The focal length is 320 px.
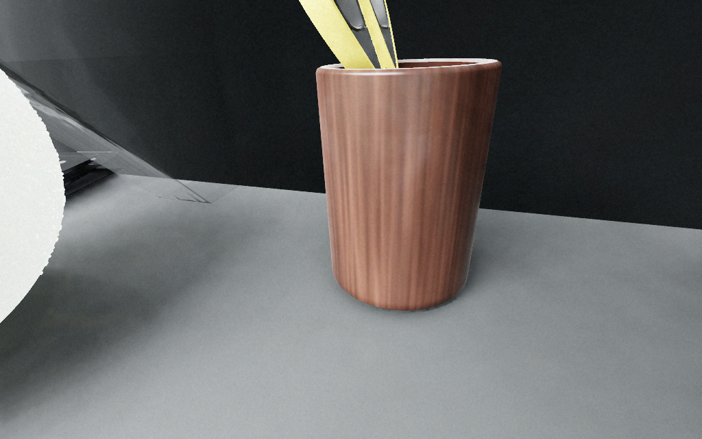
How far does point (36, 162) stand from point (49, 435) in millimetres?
103

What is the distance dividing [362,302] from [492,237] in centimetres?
10.5

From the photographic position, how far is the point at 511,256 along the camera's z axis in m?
0.194

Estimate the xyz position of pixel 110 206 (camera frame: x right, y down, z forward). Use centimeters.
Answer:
(-21.2, -1.1, 28.3)

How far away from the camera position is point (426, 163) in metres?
0.121

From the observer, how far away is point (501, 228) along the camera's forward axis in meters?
0.224

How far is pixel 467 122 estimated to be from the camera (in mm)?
118

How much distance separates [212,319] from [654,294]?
0.221 metres

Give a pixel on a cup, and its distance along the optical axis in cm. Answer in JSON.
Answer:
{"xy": [397, 132], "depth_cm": 11.6}

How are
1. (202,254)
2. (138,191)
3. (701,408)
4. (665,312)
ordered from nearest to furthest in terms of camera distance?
1. (701,408)
2. (665,312)
3. (202,254)
4. (138,191)

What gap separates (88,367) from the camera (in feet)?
0.449

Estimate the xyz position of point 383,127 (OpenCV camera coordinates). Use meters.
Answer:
(0.012, -0.033, 0.116)

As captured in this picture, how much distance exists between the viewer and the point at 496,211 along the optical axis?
0.246 metres

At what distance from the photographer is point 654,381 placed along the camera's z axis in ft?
0.398

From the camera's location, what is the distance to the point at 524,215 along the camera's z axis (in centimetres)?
23.9

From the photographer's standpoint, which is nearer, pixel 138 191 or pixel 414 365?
pixel 414 365

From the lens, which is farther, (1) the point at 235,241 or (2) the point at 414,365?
(1) the point at 235,241

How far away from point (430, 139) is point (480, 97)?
0.92 inches
